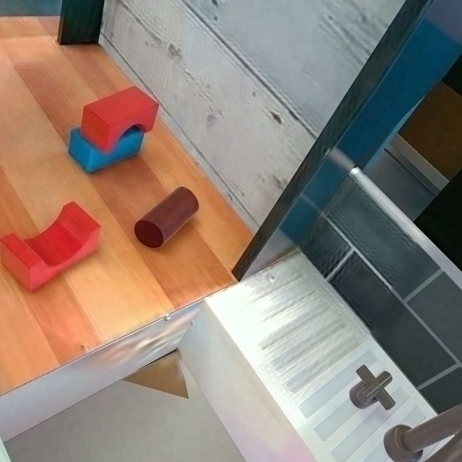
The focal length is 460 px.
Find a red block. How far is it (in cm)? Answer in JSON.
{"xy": [117, 116], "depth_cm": 37.0}
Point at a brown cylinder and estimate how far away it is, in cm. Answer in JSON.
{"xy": [178, 212], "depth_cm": 37.3}
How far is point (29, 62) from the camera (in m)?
0.47
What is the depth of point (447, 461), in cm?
22.5
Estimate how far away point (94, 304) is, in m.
0.33
